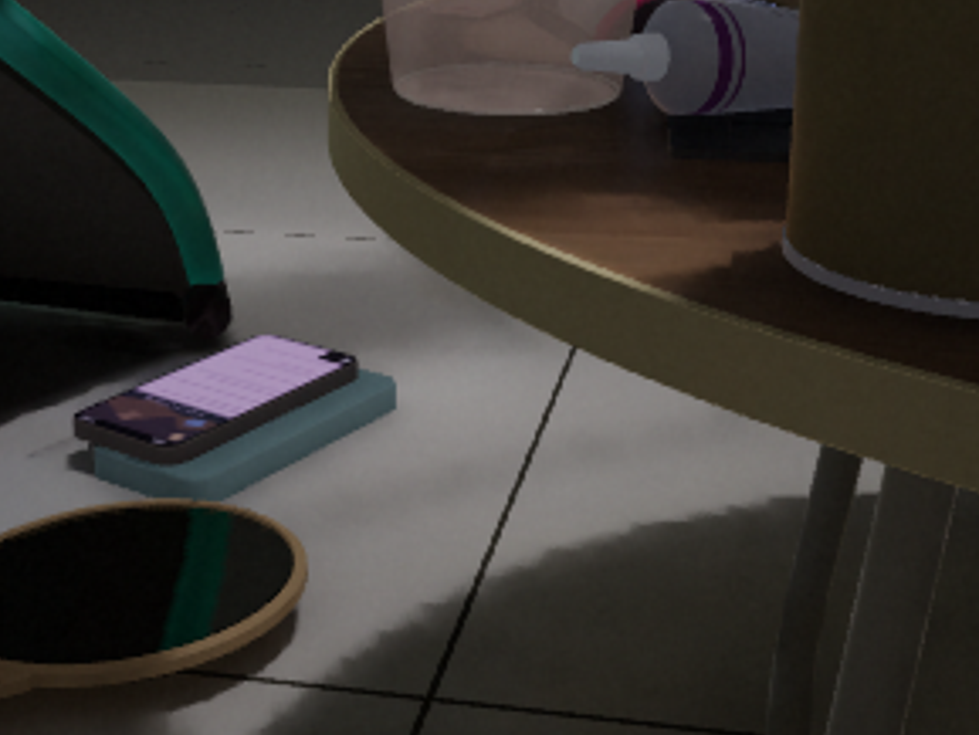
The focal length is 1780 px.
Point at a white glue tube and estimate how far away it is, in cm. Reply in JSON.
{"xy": [730, 49], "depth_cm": 39.4}
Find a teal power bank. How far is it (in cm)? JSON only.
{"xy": [259, 448], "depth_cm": 89.6}
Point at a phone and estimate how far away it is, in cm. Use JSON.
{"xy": [269, 387], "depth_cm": 94.7}
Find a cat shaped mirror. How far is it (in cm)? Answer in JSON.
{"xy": [49, 621], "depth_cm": 72.4}
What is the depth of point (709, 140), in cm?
39.2
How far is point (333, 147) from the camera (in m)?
0.433
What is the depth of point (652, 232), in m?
0.332
